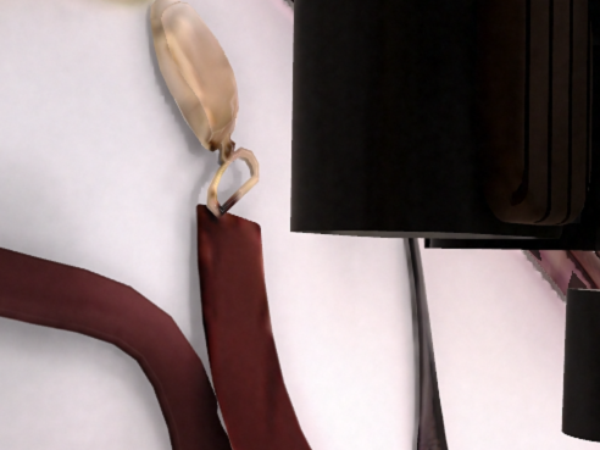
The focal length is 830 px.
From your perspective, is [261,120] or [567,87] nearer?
[567,87]

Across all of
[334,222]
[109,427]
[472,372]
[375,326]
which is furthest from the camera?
[472,372]

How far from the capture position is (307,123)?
0.047 metres

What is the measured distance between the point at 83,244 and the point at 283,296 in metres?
0.064

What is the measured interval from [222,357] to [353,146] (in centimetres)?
16.6

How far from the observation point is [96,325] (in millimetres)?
189

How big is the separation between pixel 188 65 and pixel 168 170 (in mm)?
34

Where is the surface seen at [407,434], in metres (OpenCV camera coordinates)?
(0.033, 0.064, 0.252)

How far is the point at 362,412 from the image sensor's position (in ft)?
0.797

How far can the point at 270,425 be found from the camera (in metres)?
0.202

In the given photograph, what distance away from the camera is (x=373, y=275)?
27.5 cm

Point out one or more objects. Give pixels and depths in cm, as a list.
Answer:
- dark red strap (246,362): 20.9 cm

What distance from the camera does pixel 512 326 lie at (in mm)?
318

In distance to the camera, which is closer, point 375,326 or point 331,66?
point 331,66

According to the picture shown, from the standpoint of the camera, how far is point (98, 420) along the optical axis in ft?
0.610

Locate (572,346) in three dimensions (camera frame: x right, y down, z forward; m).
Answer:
(0.036, 0.016, 0.109)

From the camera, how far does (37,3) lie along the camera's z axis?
0.228 meters

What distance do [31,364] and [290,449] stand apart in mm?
65
